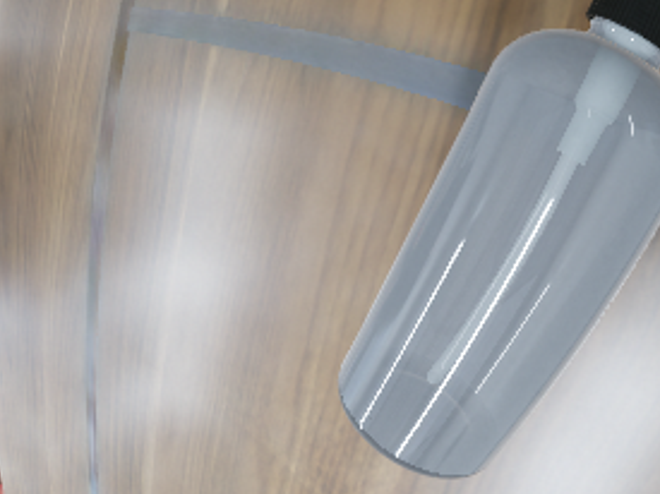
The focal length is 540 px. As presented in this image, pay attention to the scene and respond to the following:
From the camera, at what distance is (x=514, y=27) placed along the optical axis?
19.3cm

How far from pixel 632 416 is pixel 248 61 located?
24.4 cm

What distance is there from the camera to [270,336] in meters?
0.29

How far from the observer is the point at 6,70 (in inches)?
17.05

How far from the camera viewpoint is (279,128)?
0.26m

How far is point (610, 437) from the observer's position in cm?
19.2

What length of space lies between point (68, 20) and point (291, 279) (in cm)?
27.9

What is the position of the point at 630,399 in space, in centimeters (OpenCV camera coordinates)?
(11.9, 5.8, 18.6)

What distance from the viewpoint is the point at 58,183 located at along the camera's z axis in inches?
15.50

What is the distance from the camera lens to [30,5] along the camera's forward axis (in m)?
0.40

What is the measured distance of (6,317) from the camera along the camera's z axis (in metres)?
0.51

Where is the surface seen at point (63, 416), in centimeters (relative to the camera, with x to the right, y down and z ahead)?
(-25.6, 15.9, 45.9)

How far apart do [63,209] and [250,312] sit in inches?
8.16

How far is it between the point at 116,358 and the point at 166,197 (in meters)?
0.14
